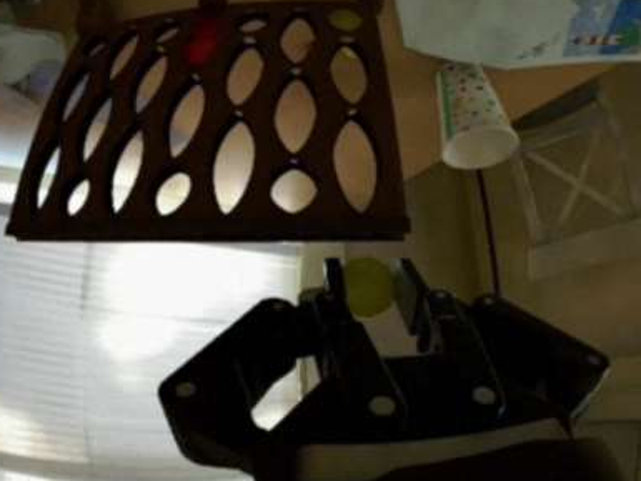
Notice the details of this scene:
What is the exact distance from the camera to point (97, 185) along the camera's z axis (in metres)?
0.178

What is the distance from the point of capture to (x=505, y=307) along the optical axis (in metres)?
0.114

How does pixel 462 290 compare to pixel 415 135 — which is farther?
pixel 462 290

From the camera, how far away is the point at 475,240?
1.301m

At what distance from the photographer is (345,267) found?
17.2 centimetres

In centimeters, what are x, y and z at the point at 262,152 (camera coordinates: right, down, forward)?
(-3.2, -4.9, 18.6)

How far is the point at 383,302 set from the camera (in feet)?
0.557

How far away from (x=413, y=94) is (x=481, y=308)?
1.213 feet

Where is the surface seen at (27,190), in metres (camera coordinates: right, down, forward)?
(-0.201, -0.033, 0.176)

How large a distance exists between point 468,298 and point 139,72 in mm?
1243

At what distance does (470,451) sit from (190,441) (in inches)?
2.66

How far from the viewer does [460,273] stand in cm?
120.0

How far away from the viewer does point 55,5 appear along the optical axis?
221mm

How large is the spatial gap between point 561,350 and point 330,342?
0.074m

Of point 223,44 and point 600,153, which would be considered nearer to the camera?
point 223,44

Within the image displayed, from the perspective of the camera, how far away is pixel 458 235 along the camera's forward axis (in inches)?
49.29

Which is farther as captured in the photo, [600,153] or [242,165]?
[600,153]

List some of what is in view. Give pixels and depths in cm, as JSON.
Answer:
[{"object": "white cup", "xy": [478, 147], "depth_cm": 37.5}, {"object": "crumpled white paper", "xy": [30, 54], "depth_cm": 24.2}, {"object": "yellow disc", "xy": [353, 20], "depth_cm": 22.6}, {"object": "brown game rack", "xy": [378, 218], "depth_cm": 17.5}, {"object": "white tissue", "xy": [453, 14], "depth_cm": 26.4}, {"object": "chair", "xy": [595, 252], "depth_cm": 75.1}]
